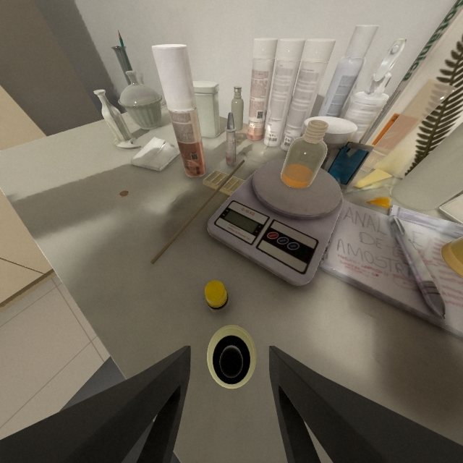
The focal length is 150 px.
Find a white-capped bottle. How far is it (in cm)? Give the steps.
Pixel: (260, 82)
Edges: (249, 98), (268, 99)
Size in pixels = sqrt((268 - 249)**2 + (99 - 98)**2) = 19 px
Real size ~ 4.7 cm
Distance from the camera = focal length * real size / size in pixels = 150 * 4.7 / 19 = 37.1 cm
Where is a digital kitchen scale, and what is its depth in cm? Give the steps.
Pixel: (270, 215)
Edges: (239, 186), (329, 239)
Size in pixels = sqrt((329 - 239)**2 + (239 - 186)**2) = 104 px
Real size ~ 16.6 cm
Distance from the camera = focal length * real size / size in pixels = 150 * 16.6 / 104 = 23.9 cm
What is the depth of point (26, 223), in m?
0.26
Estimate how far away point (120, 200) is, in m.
0.30
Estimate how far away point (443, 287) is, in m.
0.19
